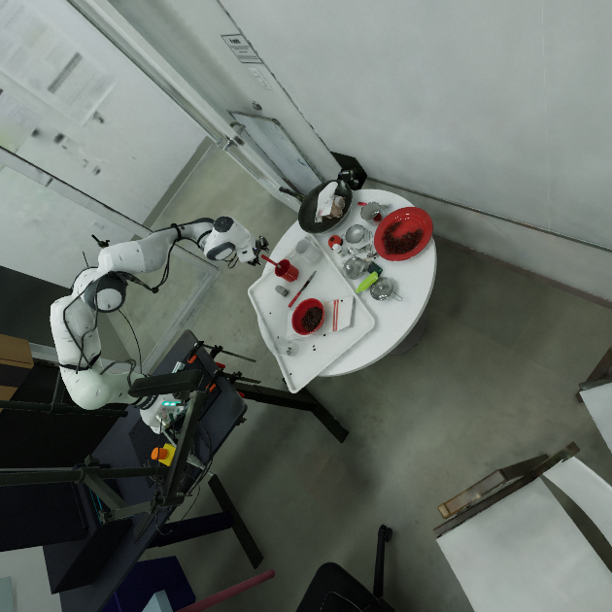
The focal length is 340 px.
Question: Measure the large red plate at column 417, row 216 to the white tray at column 305, row 366, straight line. (in metres) Round it.
Answer: 0.8m.

Question: Let me know the depth of the white tray at column 305, row 366. (in metres) Round it.
Answer: 1.4m.

